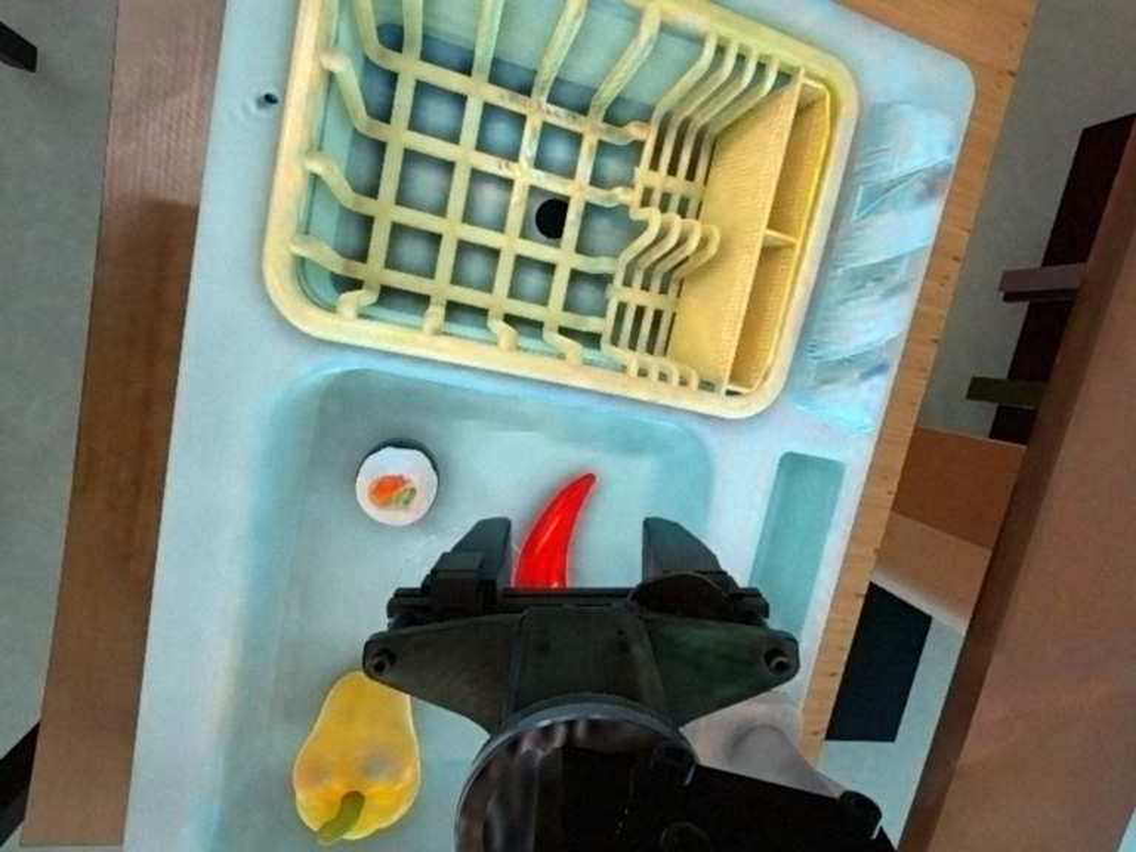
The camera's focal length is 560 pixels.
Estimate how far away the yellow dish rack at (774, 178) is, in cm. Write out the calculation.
True size ~ 18.5 cm
Edges: (282, 124), (828, 231)
Size in the image = sqrt((828 - 282)**2 + (231 - 124)**2) = 556 px
Depth = focal length * true size / size in the image = 560 * 18.5 / 556 = 18.6 cm
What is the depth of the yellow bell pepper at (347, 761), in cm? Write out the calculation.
True size ~ 4.7 cm
Edges: (306, 740), (415, 795)
Size in the image = sqrt((415 - 306)**2 + (795 - 740)**2) = 122 px
Depth = focal length * true size / size in the image = 560 * 4.7 / 122 = 21.6 cm
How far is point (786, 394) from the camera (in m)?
0.223
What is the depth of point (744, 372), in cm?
21.8
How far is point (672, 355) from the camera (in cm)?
23.8
